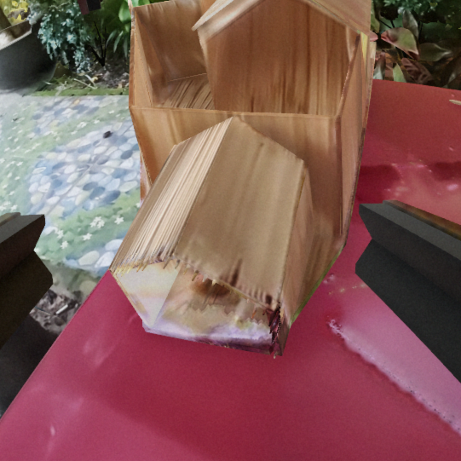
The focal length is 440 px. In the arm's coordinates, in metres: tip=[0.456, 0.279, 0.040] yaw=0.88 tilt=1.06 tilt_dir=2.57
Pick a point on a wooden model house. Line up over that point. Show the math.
Wooden model house: at (272, 45)
Where the gripper would land: (231, 321)
Error right in the image ~ 0.043 m
Error up in the image ~ 0.134 m
Image right, in the arm's axes = (cos(yaw), sin(yaw)) = (cos(0.88), sin(0.88)) = (0.637, 0.771)
Image up, in the arm's axes = (-sin(yaw), cos(yaw)) = (-0.771, 0.637)
Move = error right * image right + error up * image up = 0.043 * (0.637, 0.771) + 0.134 * (-0.771, 0.637) = (-0.076, 0.119) m
Goal = tip + move = (0.456, 0.279) + (-0.076, 0.119) = (0.380, 0.398) m
Distance to move = sqrt((-0.076)**2 + 0.119**2) = 0.141 m
Lined up before the move (within 0.02 m)? 0.141 >= 0.02, so no
